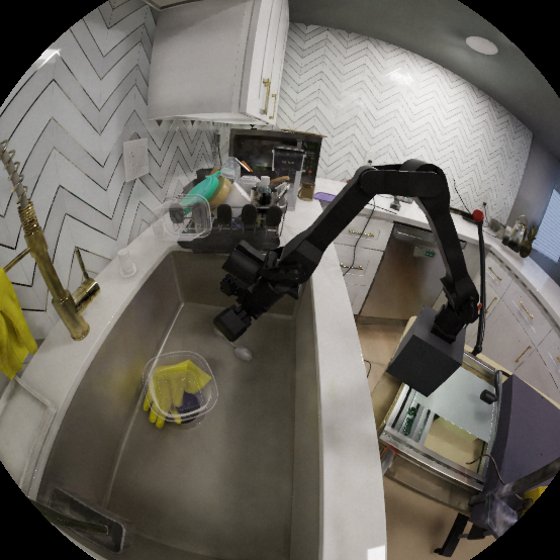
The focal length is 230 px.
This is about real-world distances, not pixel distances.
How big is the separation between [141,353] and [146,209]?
46.9 centimetres

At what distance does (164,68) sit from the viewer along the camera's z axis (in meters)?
0.41

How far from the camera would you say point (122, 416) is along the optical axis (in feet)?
1.23

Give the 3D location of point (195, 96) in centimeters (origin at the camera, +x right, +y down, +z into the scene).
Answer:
(-24.4, -52.8, 48.2)

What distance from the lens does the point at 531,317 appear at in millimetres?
762

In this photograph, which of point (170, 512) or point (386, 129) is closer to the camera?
point (170, 512)

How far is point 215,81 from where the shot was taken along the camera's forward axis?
0.46m

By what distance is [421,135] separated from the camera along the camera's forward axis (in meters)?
1.35

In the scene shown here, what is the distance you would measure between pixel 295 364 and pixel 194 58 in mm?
934

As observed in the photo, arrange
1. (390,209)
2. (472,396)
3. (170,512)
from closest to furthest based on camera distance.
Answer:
1. (170,512)
2. (472,396)
3. (390,209)

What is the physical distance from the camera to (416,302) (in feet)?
5.08

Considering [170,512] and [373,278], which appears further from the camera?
[373,278]

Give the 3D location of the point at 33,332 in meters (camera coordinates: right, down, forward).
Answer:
(-0.487, 0.099, 0.256)

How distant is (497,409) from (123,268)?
3.650 ft

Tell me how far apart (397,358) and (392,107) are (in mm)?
1795

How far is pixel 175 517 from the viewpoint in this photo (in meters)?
0.25

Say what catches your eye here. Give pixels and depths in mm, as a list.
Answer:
- cabinet door [250,73]: 446 mm
- clear plastic container [166,387]: 481 mm
- gold faucet [73,305]: 291 mm
- yellow rubber glove [29,341]: 179 mm

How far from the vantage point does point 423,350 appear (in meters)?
0.42
